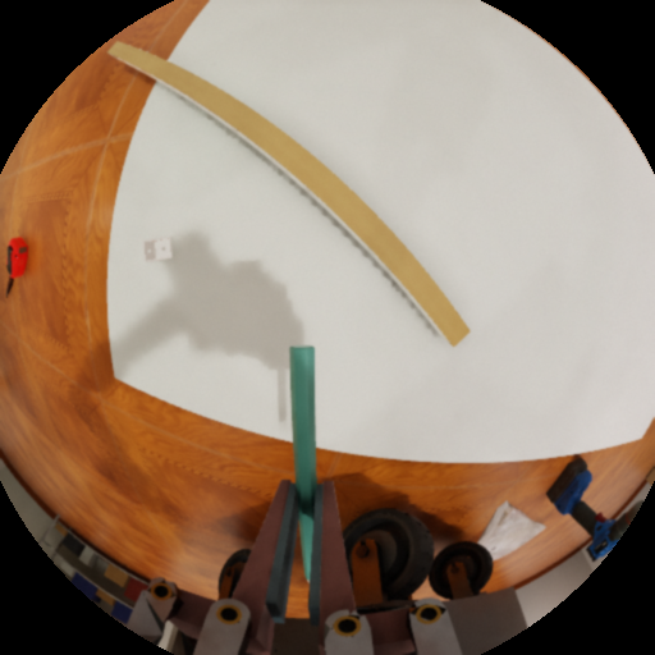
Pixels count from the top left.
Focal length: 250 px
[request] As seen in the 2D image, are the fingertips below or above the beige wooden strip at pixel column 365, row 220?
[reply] Below
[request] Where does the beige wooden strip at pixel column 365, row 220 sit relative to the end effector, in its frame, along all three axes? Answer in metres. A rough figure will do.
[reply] Right by 0.04 m; up by 0.15 m; forward by 0.08 m
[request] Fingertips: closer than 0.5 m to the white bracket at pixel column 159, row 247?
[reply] Yes
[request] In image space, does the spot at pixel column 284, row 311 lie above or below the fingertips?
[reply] Above
